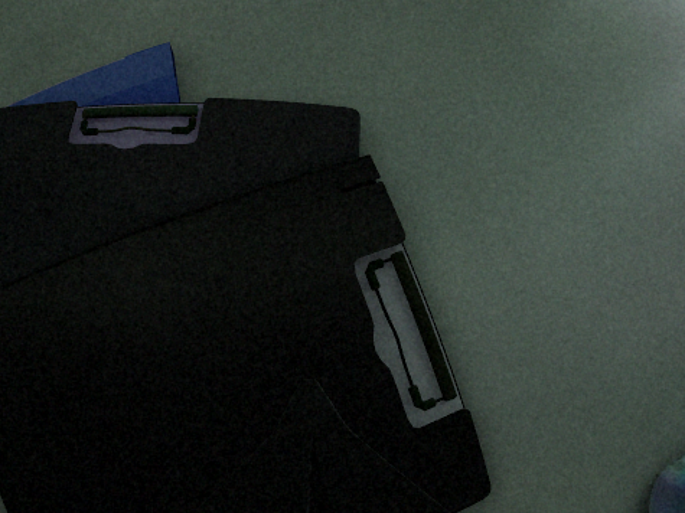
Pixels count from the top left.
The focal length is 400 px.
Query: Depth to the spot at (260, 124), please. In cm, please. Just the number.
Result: 25.9
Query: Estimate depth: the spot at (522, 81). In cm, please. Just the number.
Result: 32.5
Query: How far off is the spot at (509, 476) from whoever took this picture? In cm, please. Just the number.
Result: 22.0
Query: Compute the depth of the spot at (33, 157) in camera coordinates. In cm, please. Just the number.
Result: 23.2
